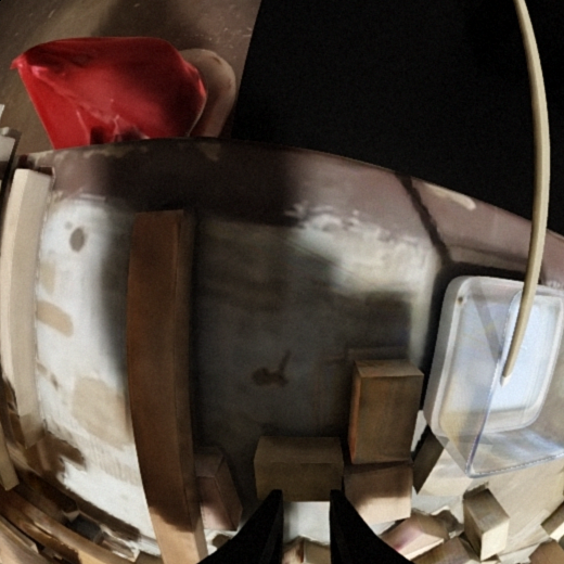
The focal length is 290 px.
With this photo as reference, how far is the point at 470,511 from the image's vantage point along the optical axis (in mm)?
86

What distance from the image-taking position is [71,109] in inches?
9.39

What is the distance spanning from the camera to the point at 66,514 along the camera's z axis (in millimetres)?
106

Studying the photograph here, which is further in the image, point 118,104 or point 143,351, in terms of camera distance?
point 118,104

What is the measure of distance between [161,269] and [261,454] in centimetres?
6.8

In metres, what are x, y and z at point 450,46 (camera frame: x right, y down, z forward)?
(0.165, -0.248, 0.198)

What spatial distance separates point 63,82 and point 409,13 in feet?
1.24

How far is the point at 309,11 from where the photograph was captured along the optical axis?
20.9cm

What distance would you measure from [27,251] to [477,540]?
24.3 centimetres

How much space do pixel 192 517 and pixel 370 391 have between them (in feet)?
0.26

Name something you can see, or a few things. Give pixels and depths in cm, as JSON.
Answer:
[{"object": "wooden block", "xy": [304, 460], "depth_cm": 8.4}, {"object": "reddish brown slat", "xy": [169, 443], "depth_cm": 8.0}, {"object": "wooden slat", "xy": [16, 297], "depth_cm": 9.3}]

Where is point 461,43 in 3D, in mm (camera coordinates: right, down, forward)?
(180, -257, 196)

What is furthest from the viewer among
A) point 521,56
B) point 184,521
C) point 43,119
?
point 43,119

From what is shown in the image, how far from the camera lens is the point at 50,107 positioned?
22.2cm

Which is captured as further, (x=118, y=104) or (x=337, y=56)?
(x=118, y=104)

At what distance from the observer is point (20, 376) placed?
0.10 meters

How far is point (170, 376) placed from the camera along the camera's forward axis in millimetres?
81

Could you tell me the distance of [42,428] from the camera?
0.11 metres
